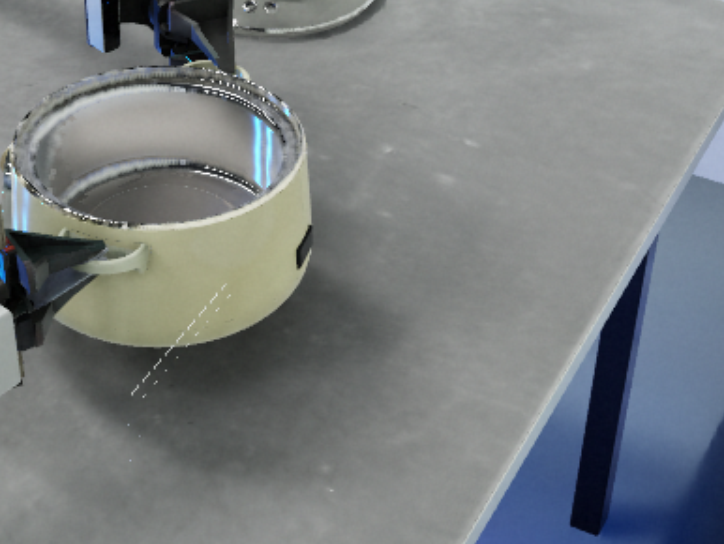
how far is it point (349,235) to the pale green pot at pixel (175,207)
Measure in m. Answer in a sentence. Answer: I get 0.18 meters.
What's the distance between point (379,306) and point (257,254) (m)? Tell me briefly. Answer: Roughly 0.19 meters in a straight line.
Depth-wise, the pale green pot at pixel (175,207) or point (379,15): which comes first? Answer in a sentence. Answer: The pale green pot at pixel (175,207) sits closer.
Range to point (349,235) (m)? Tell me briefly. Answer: 1.75 meters.
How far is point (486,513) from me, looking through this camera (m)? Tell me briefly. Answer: Close to 1.51 meters.
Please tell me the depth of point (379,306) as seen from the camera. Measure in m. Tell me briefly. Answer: About 1.68 meters.
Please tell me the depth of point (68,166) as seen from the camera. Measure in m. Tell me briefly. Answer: 1.65 meters or so.
